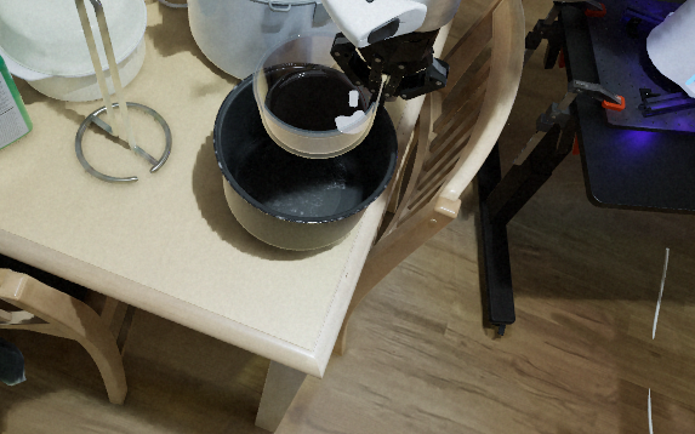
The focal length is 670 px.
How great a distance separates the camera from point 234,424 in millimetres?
1588

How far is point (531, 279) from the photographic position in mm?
1878

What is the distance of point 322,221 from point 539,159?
34.42 inches

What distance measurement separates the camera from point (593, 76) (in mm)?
1238

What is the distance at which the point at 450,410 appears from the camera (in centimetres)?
168.8

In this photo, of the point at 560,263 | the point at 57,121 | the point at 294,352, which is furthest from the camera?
the point at 560,263

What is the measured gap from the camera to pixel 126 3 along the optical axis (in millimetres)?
926

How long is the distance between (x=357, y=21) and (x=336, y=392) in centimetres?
123.5

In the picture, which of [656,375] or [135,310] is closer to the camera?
[135,310]

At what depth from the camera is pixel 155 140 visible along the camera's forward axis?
99.3cm

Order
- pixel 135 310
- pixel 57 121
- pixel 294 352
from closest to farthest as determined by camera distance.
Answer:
pixel 294 352
pixel 57 121
pixel 135 310

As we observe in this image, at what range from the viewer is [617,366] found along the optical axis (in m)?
1.813

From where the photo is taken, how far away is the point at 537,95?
84.75 inches

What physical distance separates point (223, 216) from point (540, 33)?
757 millimetres

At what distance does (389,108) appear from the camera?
1086mm

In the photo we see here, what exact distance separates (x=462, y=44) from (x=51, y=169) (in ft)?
2.424

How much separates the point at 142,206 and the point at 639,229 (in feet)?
5.152

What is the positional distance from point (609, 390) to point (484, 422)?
0.365 meters

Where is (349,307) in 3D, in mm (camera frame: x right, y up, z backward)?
(5, -183, -1363)

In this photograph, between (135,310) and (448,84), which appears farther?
(135,310)

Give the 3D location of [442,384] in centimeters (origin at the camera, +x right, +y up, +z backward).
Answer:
(24.0, -42.7, -171.1)

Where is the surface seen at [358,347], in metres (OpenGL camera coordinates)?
(0.028, -0.332, -1.715)

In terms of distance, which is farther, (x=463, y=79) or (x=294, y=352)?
(x=463, y=79)
